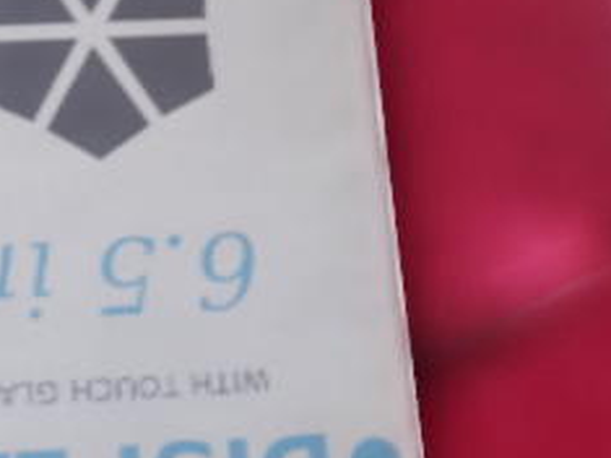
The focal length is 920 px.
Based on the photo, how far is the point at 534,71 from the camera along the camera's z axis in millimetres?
149

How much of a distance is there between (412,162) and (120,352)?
0.176 ft

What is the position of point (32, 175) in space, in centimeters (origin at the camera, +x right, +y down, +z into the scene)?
(-4.1, -0.8, 13.4)

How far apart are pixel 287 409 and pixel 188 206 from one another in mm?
33

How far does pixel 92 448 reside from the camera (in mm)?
130

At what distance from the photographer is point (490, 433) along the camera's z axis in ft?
0.465

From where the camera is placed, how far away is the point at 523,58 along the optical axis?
149mm

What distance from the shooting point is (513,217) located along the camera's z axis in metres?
0.146

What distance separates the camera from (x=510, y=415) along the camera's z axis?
0.467 feet

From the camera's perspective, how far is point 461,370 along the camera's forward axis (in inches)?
5.61

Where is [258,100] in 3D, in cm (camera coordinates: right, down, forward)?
(-0.7, -1.9, 13.7)

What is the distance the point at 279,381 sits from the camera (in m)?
0.133

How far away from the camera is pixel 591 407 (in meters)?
0.143

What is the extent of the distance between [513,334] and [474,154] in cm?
2.9

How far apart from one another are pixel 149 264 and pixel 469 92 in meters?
0.058

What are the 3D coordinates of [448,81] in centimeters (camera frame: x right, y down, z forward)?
(2.3, -2.4, 14.7)
